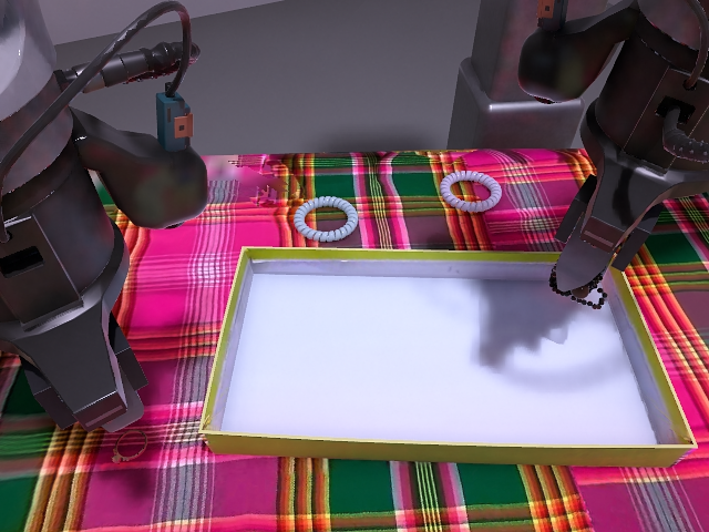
Please tell me the depth of the open box tray at pixel 537,388 as seen from the camera.
=> About 14.8in
The spot at 360,408 vs the spiral hair tie at pixel 335,202: is the first one farther from the camera? Write 1 for yes and 0 for no.
=> 0
depth of the spot at 470,265
=> About 16.9in
What's the range from the camera to the spot at 651,409?
=> About 14.2in
Is the spot at 8,122 nearer the camera than the spot at 404,390, or is it the reverse?
=> The spot at 8,122
How far do you reckon the spiral hair tie at pixel 335,202 is from the open box tray at pixel 537,388?
=> About 9.2in
